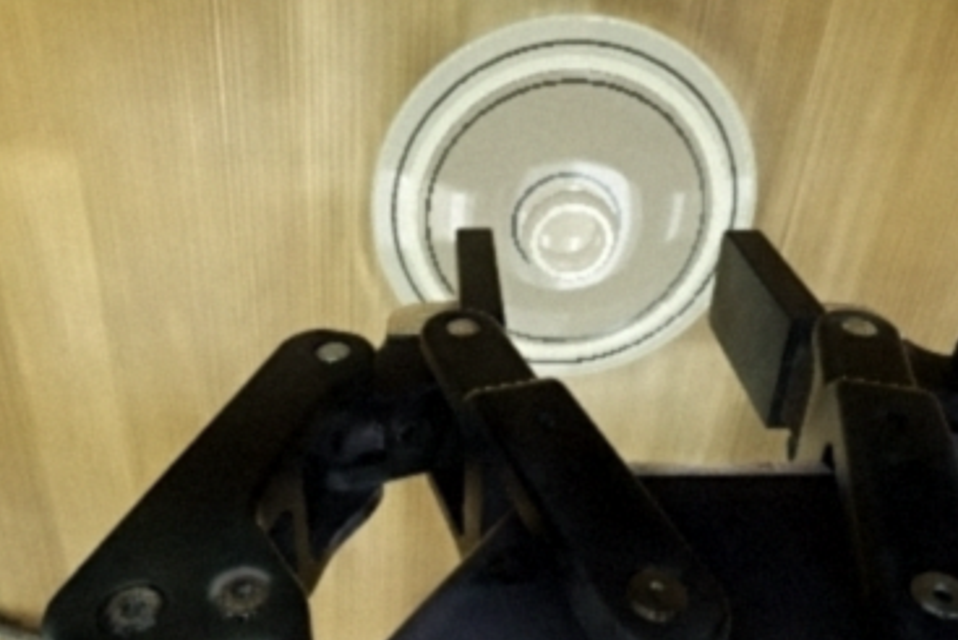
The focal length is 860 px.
vertical error from the gripper axis to the cable at column 1, row 636, wrist view	15.1 centimetres down
left or right from the gripper to the cable at column 1, row 636	Left
left/right shift for the point at column 917, row 257	9.2 centimetres right
range to the cable at column 1, row 636	28.0 centimetres
TCP to the point at column 917, row 257 along tool axis	4.6 centimetres
